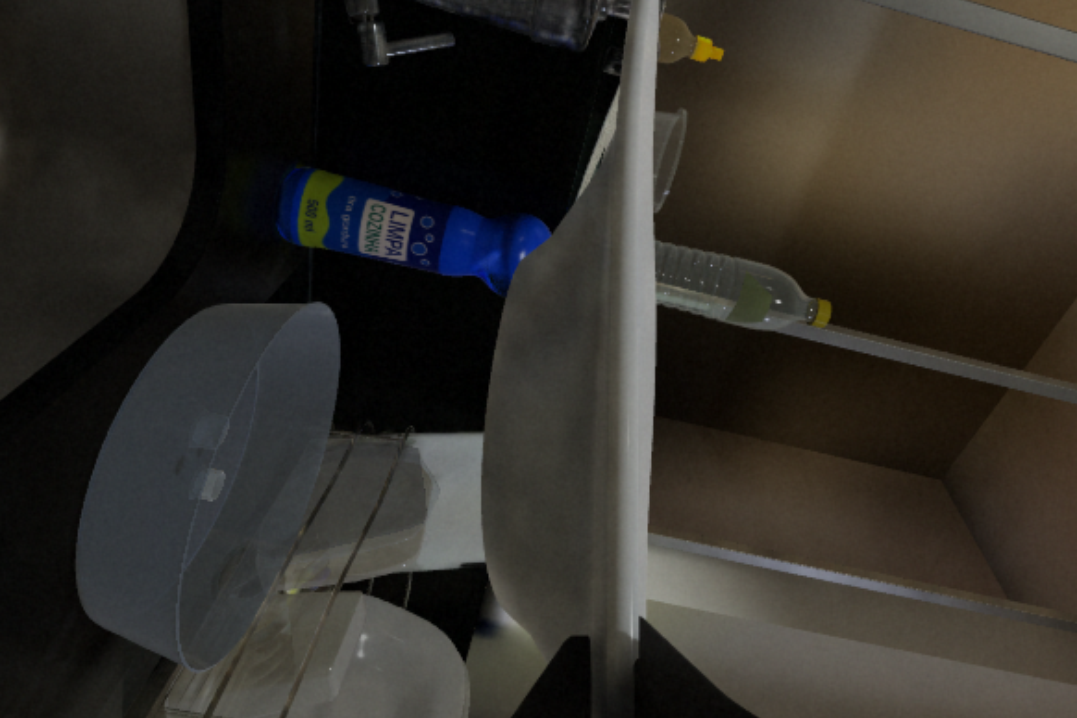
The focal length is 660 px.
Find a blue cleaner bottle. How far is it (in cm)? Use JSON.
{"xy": [465, 232], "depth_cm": 56.2}
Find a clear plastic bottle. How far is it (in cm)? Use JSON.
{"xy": [767, 306], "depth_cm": 68.0}
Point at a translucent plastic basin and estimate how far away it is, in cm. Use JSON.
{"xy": [206, 458], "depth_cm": 37.7}
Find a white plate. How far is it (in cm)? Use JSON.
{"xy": [580, 446], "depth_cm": 11.5}
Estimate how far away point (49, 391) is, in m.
0.34
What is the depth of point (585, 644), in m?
0.09
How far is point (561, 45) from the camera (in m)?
0.43
